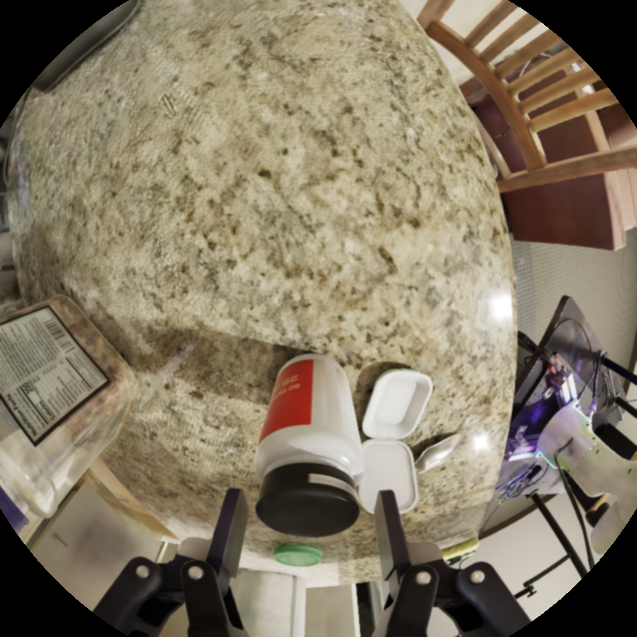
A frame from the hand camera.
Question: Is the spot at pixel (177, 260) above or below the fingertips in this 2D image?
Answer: Above.

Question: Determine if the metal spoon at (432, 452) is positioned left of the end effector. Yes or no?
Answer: No.

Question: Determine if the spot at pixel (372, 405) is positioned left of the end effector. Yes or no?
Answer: No.

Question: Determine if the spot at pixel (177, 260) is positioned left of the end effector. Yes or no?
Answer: Yes.

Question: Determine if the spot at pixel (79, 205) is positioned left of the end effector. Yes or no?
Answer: Yes.

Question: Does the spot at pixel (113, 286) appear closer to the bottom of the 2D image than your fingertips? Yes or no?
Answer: No.

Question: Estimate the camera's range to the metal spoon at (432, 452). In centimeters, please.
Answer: 18.6

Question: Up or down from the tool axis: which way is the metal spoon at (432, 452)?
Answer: down

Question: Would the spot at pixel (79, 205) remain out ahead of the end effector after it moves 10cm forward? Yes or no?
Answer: No.

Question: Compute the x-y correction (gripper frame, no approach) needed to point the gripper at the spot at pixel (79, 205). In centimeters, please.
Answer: left 20.3 / up 16.1

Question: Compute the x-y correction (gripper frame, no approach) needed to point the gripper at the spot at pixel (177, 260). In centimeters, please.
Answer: left 9.2 / up 10.1

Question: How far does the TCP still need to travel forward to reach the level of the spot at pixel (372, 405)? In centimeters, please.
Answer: 7.7

